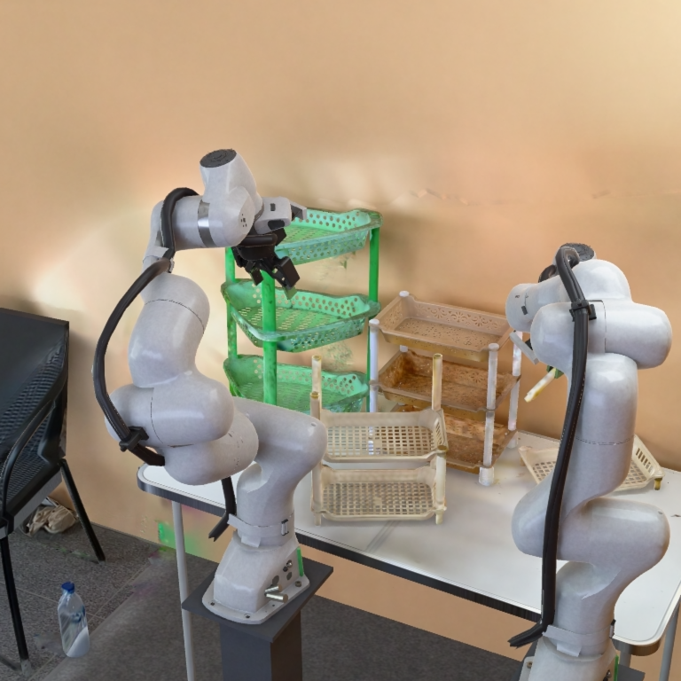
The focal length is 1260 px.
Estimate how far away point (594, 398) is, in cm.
194.5
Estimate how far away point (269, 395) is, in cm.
286.4
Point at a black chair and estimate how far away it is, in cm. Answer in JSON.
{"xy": [35, 450], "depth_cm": 353.8}
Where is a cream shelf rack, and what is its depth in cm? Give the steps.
Location: (432, 470)
Opposite edges: (311, 490), (444, 489)
Span in the image = √((444 − 311)² + (490 − 489)²) = 133 px
Actual span ≈ 27.9 cm
Depth = focal length × actual span / span in the image = 1260 × 27.9 / 133 = 264.3 cm
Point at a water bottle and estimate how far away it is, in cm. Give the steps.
Location: (74, 639)
Opposite edges: (59, 627), (86, 623)
Span in the image = √((86 − 59)² + (627 − 623)²) = 27 px
Actual span ≈ 7.1 cm
Depth = focal length × actual span / span in the image = 1260 × 7.1 / 27 = 331.3 cm
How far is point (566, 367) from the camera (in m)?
2.004
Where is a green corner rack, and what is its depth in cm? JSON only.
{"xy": [280, 339], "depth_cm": 278.8}
